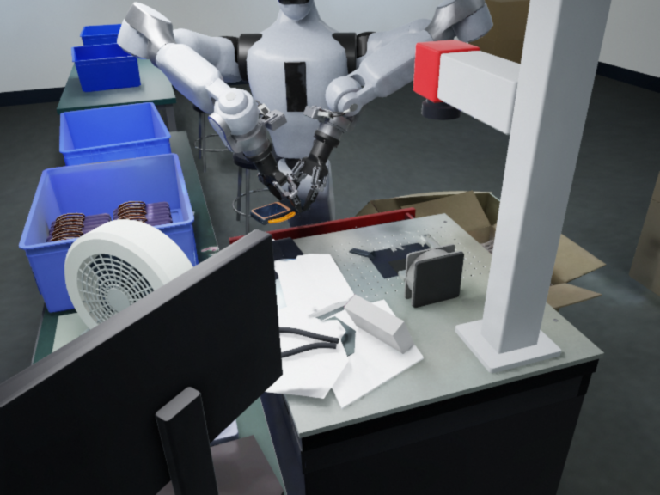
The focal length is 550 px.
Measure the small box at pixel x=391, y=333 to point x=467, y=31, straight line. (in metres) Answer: 0.78 m.
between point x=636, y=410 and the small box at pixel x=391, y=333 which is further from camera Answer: Point x=636, y=410.
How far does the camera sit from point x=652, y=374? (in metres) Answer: 2.15 m.
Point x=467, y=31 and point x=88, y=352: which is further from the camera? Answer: Point x=467, y=31.
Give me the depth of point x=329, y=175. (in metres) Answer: 1.79 m.
